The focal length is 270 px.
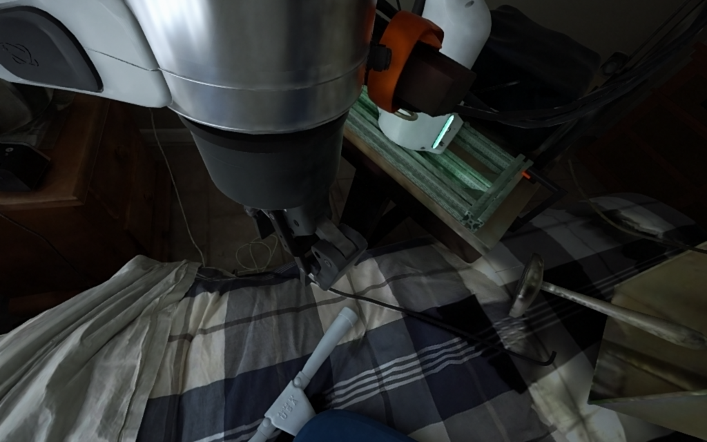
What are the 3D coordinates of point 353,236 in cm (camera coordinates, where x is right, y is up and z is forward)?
(0.0, -0.9, 16.5)

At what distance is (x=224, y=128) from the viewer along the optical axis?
9.2cm

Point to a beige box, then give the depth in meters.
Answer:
(670,362), 0.463 meters

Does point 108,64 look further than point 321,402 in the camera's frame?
No

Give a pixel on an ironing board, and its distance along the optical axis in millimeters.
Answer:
[301, 425], 373 millimeters

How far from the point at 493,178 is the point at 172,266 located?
2.264 feet

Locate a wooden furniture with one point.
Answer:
[138, 195]

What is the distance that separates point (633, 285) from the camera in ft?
1.786

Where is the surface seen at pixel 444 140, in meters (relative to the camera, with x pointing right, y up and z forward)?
(0.199, 0.176, 0.593)

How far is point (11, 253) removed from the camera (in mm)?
676

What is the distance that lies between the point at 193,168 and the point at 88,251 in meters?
0.722

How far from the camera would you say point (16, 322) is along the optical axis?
0.896 meters

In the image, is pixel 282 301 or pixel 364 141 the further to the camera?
pixel 364 141

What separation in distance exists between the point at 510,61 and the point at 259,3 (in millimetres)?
762

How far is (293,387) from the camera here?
0.391 metres

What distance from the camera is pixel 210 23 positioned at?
66 mm

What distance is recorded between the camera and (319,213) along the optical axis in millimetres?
162

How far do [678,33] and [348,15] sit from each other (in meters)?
0.635

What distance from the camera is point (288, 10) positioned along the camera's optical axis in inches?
2.64

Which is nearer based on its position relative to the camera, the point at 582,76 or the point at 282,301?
the point at 282,301
